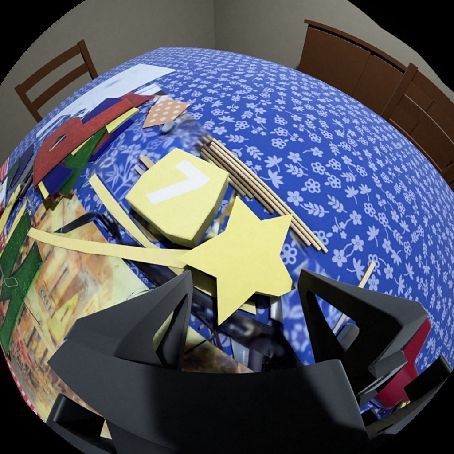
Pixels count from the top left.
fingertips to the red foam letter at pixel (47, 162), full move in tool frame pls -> 28.9 centimetres left, 9.9 centimetres up and 11.0 centimetres forward
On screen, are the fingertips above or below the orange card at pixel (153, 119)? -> Below
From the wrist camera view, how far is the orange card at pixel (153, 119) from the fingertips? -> 25.5 centimetres
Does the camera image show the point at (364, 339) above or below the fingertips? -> Below
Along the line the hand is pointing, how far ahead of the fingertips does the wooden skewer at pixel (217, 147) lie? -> 12.6 centimetres
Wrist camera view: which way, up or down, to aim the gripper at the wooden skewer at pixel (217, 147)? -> Up
